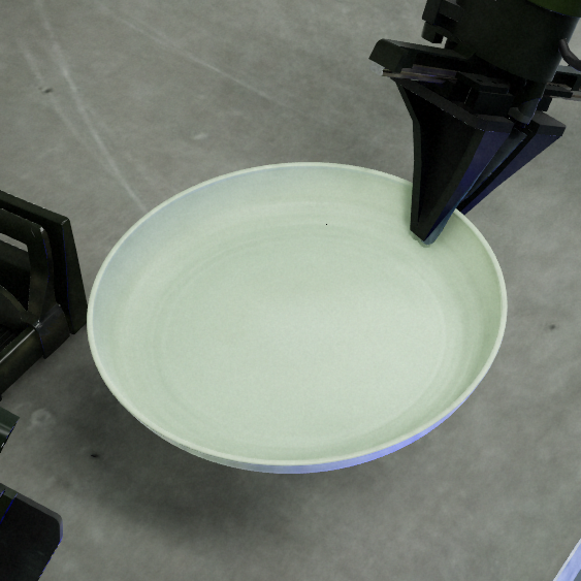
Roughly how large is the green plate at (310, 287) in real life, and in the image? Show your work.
True size ≈ 19.7 cm
Opposite edges: (86, 317), (506, 317)
Apparent size = 506 - 86 = 420 px
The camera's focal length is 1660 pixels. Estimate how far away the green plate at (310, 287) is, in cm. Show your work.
Distance = focal length · true size / apparent size = 1660 · 19.7 / 420 = 77.9 cm
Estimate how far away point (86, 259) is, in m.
1.013
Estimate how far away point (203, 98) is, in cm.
112.7
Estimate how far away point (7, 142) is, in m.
1.101
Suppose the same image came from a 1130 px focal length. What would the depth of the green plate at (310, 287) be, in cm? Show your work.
Distance = focal length · true size / apparent size = 1130 · 19.7 / 420 = 53.0 cm
